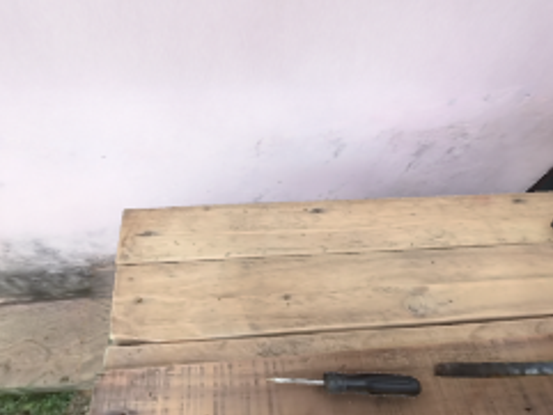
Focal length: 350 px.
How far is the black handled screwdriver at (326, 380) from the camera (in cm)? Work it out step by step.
Actual size ≈ 13.6 cm
Edge pixels: (271, 378), (422, 386)
Apparent size = √((422 − 271)² + (386 − 378)²) = 151 px
Depth = focal length × actual size ÷ apparent size = 350 × 13.6 ÷ 151 = 31.5 cm
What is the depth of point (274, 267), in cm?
43.3
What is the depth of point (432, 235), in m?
0.474
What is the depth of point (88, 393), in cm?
117.0
